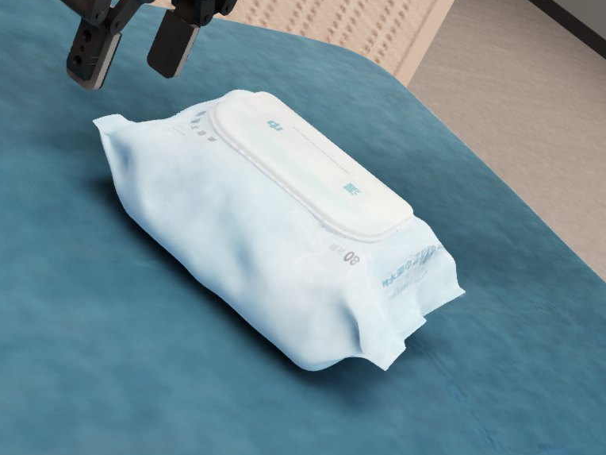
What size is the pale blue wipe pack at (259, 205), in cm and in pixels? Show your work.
Real span ~ 17.0 cm
Endpoints: (159, 119), (411, 334)
Span in pixels = sqrt((411 - 159)**2 + (334 - 119)**2) = 331 px
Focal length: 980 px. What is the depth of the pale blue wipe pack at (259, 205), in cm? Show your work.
Depth = focal length * real span / span in pixels = 980 * 17.0 / 331 = 50.3 cm
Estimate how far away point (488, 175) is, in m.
0.83
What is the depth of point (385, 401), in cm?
49.9
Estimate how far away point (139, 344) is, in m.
0.45
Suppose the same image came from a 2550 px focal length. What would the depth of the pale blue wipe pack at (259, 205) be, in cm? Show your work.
Depth = focal length * real span / span in pixels = 2550 * 17.0 / 331 = 131.0 cm
